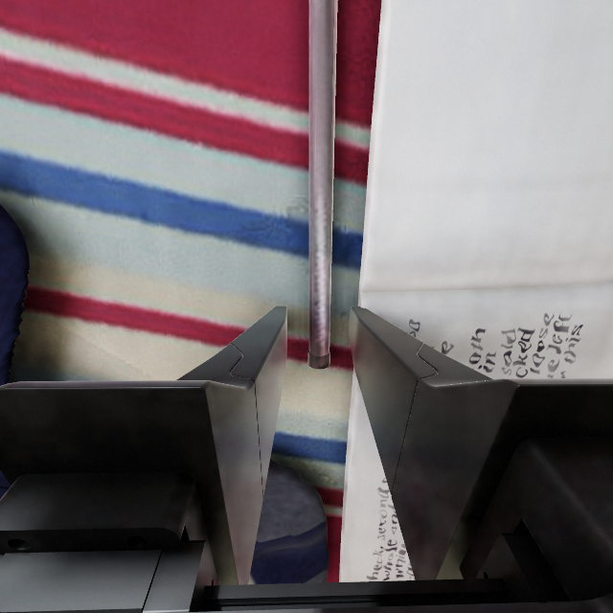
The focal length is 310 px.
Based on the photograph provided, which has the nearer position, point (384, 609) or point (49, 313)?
point (384, 609)

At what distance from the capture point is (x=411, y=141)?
8.9cm

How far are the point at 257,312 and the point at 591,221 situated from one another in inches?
4.39

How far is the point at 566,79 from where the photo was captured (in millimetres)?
86

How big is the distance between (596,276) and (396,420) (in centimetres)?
9.2

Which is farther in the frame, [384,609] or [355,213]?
[355,213]

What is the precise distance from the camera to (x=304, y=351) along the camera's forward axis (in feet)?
0.389

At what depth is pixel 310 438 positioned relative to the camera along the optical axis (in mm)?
131

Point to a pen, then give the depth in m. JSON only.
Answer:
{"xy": [321, 203], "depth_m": 0.095}

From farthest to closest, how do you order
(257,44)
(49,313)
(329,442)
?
(329,442) → (49,313) → (257,44)

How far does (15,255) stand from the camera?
9.1 centimetres

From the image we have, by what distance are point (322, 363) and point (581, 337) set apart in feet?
0.299

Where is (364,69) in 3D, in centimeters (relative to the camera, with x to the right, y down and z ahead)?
(1.7, -6.9, 9.1)

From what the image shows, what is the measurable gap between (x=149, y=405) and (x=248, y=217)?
7.7cm

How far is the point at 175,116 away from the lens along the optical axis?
93 millimetres

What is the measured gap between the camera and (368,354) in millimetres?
89

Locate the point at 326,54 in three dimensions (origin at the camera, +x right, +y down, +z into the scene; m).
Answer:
(0.005, -0.067, 0.083)

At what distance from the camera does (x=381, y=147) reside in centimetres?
9.0
